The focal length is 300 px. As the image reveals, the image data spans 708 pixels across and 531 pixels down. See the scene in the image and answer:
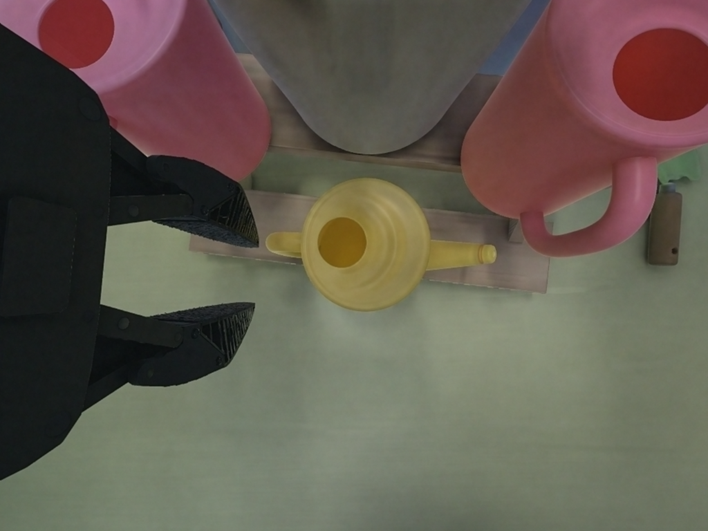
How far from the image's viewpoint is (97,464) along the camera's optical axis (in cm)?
37.9

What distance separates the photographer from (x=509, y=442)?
0.360 metres

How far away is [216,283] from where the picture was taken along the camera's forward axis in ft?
1.258

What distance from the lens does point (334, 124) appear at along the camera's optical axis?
182mm

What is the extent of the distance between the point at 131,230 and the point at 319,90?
37.7 centimetres

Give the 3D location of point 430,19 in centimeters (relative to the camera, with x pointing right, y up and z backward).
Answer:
(2.5, 7.9, -9.5)

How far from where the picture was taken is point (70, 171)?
0.061 metres

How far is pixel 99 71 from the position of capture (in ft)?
0.432

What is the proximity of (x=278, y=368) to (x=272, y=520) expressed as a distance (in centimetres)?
18.7

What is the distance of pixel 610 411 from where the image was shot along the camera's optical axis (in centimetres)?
35.7

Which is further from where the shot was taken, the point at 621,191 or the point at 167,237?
the point at 167,237

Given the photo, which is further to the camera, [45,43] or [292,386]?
[292,386]

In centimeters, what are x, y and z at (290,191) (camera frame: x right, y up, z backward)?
(-8.3, 9.7, -38.5)

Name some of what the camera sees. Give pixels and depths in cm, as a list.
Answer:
- yellow watering can (388, 240): 21.5 cm

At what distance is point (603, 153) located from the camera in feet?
0.432

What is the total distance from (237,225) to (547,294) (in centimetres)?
37.3

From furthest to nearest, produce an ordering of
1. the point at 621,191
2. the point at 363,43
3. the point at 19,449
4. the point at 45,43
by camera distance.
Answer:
the point at 45,43
the point at 621,191
the point at 363,43
the point at 19,449

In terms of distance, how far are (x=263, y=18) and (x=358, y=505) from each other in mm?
464
